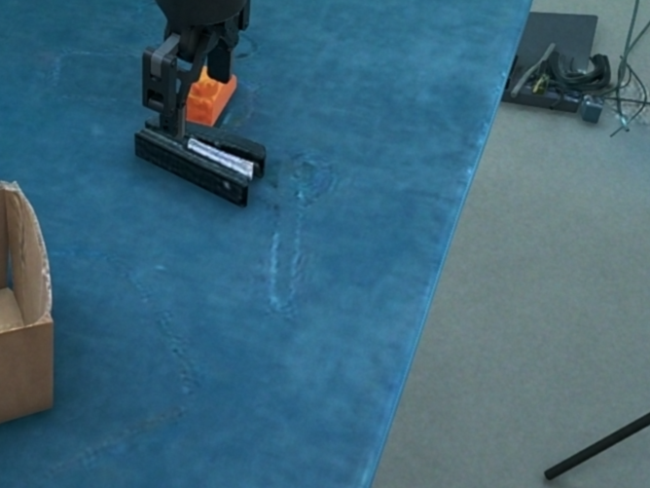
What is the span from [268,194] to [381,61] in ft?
0.732

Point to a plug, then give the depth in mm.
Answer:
[589,109], 2276 mm

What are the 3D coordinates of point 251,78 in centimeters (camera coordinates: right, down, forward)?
(-7.2, -16.2, 119.2)

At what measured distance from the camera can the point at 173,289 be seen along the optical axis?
1.008 metres

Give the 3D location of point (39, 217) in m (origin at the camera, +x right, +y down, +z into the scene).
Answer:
(-0.246, -0.023, 1.046)

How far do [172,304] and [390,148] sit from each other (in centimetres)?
27.5

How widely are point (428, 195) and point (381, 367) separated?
20.2cm

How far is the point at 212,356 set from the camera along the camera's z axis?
96.7cm

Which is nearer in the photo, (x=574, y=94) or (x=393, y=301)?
(x=393, y=301)

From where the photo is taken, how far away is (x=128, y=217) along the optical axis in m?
1.056

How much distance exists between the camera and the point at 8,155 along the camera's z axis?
109.1 centimetres

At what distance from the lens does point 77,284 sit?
3.285 ft

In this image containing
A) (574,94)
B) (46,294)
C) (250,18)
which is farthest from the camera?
(574,94)

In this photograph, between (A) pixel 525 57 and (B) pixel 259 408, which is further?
(A) pixel 525 57

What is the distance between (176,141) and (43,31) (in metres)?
0.226

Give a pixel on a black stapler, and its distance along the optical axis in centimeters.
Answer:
(223,155), 108.4 centimeters

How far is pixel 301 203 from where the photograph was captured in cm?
108.7

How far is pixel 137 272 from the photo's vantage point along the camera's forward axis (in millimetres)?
1016

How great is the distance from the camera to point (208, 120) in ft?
3.712
